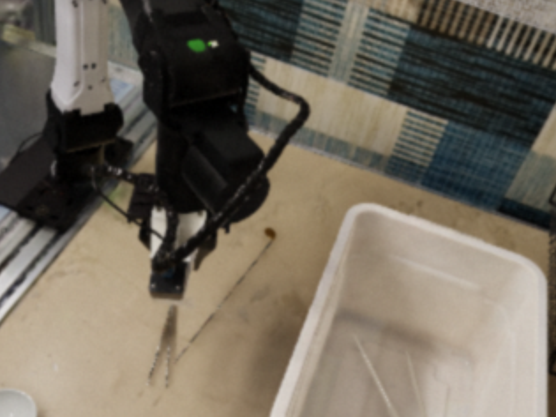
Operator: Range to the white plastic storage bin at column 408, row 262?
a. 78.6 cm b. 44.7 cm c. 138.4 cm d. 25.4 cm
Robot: a.
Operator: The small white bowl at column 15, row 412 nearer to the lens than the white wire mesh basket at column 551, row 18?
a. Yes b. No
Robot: a.
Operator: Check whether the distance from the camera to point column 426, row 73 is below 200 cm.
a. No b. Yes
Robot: b.
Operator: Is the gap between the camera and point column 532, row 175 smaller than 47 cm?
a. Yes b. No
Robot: b.
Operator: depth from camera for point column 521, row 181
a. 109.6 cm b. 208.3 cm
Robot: a.
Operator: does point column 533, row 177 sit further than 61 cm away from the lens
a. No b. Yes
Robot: b.
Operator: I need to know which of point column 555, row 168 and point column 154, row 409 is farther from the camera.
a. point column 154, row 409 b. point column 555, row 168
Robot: b.
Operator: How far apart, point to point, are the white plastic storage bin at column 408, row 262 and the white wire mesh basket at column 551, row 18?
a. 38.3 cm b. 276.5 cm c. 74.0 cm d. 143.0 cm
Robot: a.
